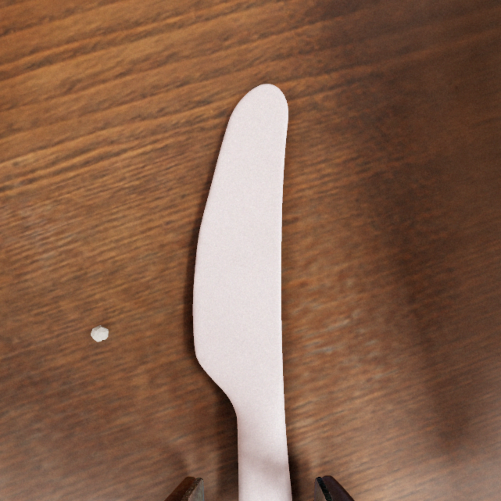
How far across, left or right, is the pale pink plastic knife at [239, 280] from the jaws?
0.5 cm left
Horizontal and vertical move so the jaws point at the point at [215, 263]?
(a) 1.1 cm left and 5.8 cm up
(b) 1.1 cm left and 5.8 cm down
(a) 1.1 cm left and 5.8 cm up
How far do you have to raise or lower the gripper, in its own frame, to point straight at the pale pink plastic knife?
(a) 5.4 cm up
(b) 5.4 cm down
(a) 5.4 cm up
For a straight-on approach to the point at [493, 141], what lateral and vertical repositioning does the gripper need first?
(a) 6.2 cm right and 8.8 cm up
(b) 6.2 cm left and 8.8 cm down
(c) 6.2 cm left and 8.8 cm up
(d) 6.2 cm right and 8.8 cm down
(a) 6.2 cm right and 8.8 cm up
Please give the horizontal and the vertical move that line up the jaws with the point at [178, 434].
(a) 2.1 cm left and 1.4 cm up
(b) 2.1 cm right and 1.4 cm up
(a) 2.1 cm left and 1.4 cm up
